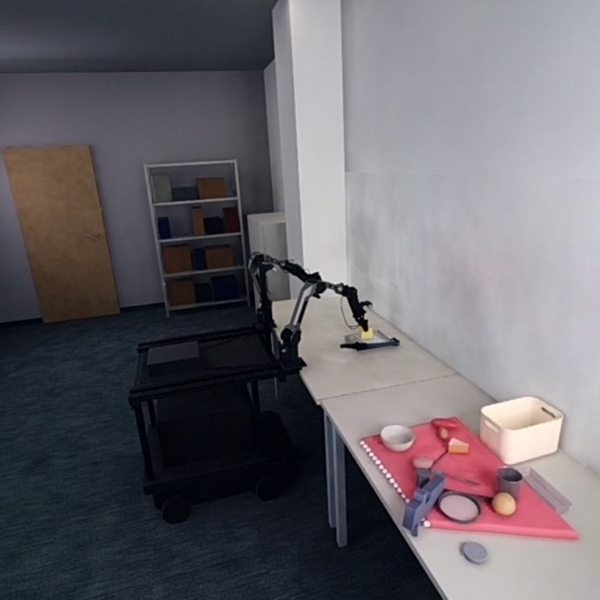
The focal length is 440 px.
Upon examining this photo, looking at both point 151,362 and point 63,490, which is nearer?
point 151,362

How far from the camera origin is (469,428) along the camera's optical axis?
1679 mm

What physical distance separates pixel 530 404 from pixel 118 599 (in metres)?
1.874

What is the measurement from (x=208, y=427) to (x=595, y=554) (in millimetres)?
1721

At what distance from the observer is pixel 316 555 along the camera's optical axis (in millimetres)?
2061

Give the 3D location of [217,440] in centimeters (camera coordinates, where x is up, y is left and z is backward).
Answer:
(-74.8, 44.0, -236.9)

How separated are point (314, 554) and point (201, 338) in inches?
50.93

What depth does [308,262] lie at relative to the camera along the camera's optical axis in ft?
10.877

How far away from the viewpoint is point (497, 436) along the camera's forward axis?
4.841ft

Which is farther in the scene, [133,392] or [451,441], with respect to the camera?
[133,392]

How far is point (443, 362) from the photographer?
2207mm

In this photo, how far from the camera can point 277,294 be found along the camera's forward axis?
4349 millimetres

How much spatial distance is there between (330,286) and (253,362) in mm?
573

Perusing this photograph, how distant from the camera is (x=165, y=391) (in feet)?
6.725

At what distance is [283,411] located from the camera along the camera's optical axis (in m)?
3.259

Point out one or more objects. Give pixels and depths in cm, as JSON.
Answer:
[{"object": "blue-grey disc", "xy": [473, 548], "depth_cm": 115.7}, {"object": "shallow round pan", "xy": [467, 514], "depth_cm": 124.4}, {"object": "cream tub", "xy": [523, 436], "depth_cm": 144.5}, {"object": "bowl", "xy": [397, 438], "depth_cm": 159.5}]

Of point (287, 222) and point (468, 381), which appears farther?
point (287, 222)

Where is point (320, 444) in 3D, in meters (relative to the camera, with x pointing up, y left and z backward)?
(-0.931, -0.133, -2.852)
